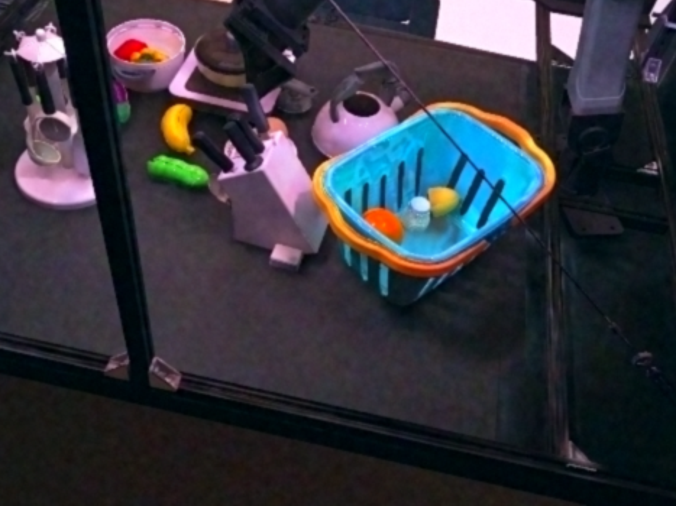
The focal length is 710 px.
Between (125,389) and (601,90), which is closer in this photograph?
(125,389)

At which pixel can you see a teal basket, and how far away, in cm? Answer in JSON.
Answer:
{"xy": [446, 239], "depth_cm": 92.7}

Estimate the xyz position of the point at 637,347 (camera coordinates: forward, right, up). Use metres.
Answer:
(0.854, 0.352, -0.112)

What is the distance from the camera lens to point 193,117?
1.030 m

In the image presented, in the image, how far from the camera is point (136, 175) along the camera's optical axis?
0.941 meters

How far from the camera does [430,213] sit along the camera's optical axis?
954 millimetres

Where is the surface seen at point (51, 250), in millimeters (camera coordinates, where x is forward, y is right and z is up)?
(843, -346, 3)

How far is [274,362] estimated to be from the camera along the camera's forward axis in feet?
2.559

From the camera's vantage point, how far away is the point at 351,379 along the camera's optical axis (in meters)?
0.777

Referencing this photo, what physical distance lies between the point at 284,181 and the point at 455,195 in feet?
0.787

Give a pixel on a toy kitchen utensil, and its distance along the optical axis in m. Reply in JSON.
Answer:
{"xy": [64, 123], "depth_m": 0.820}

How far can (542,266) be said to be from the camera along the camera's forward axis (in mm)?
911

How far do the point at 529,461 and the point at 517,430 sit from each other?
1.92 inches

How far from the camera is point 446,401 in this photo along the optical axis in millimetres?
774

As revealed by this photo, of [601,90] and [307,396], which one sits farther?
[601,90]

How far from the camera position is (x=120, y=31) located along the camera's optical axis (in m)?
1.064

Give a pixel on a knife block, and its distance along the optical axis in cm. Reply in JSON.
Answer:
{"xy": [288, 206], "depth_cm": 81.7}

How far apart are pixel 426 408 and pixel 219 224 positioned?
13.64 inches

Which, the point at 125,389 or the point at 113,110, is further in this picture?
the point at 125,389

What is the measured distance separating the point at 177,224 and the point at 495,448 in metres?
0.463
